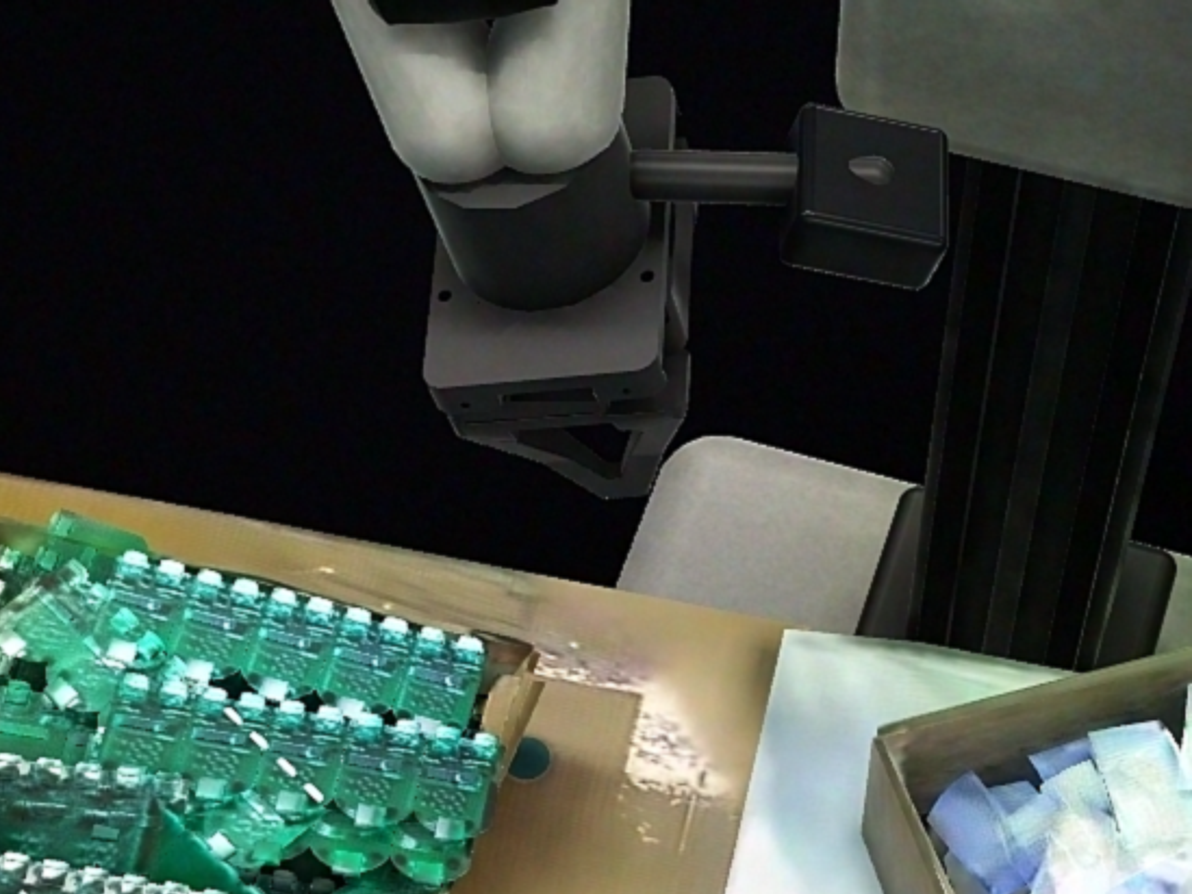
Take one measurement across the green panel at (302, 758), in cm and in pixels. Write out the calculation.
True size ≈ 13.5 cm
Edges: (104, 725), (497, 792)
Size in the image = √((497 − 104)² + (792 − 725)²) = 399 px
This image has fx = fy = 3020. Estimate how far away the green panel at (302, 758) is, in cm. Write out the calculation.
Depth = focal length × true size ÷ size in the image = 3020 × 13.5 ÷ 399 = 102.2 cm
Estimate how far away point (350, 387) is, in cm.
211.4
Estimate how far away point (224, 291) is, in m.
2.165
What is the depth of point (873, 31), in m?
1.055
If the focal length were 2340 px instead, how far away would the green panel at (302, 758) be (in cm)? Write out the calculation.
Depth = focal length × true size ÷ size in the image = 2340 × 13.5 ÷ 399 = 79.2 cm
